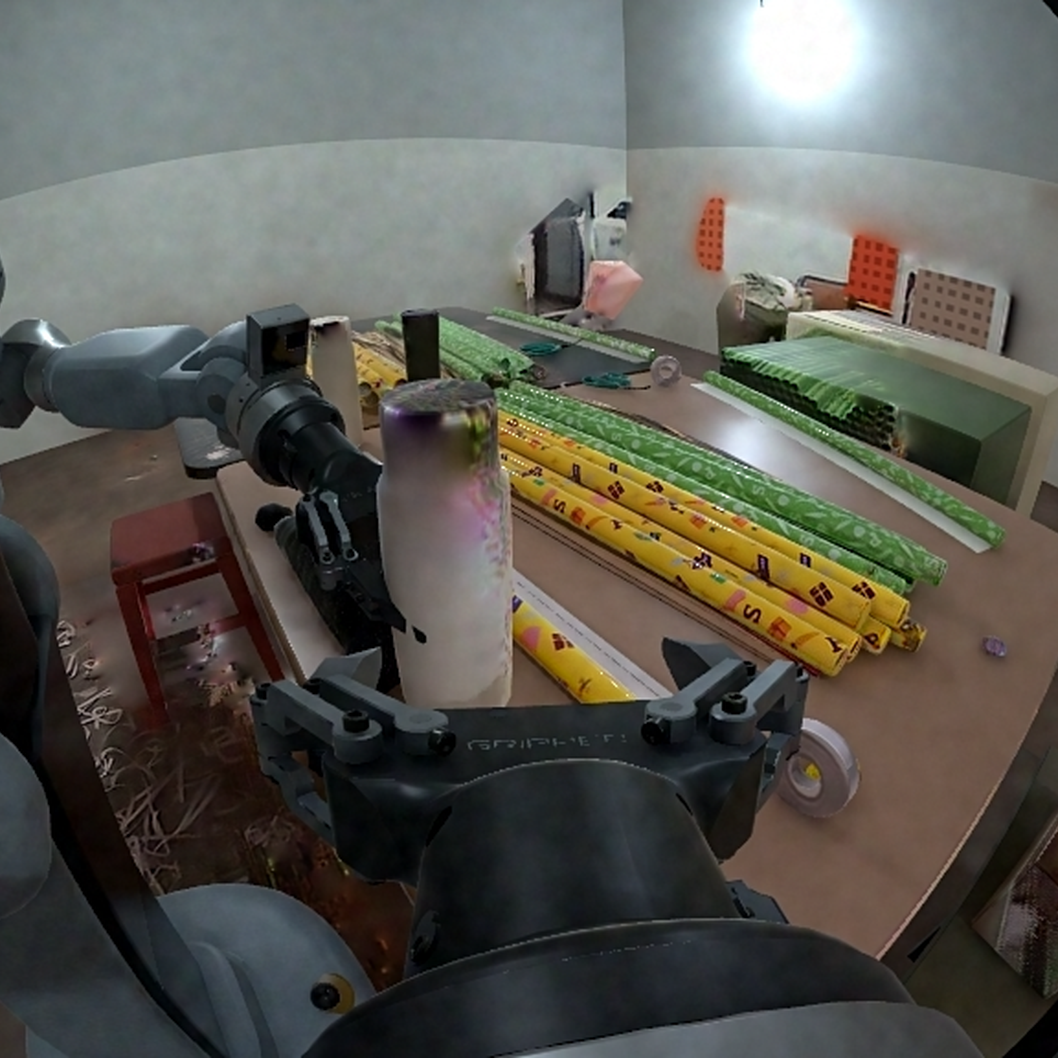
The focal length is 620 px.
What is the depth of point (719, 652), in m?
0.18
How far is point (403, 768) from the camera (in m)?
0.11
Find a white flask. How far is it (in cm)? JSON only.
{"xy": [447, 474], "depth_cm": 28.0}
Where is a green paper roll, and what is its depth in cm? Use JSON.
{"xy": [869, 471], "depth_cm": 80.7}
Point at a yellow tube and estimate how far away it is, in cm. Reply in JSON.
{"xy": [829, 597], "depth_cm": 48.2}
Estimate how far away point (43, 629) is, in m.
0.35
